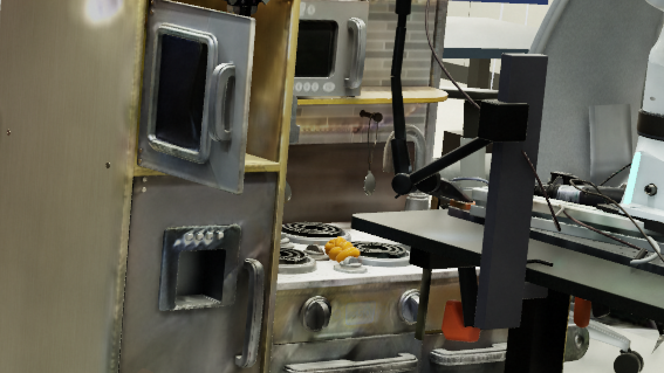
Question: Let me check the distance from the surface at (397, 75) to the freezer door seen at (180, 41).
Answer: 1.0 feet

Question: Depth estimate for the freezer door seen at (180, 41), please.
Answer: 10.2 feet

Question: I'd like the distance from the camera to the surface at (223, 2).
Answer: 11.3 feet

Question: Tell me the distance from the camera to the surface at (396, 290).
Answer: 11.6 feet

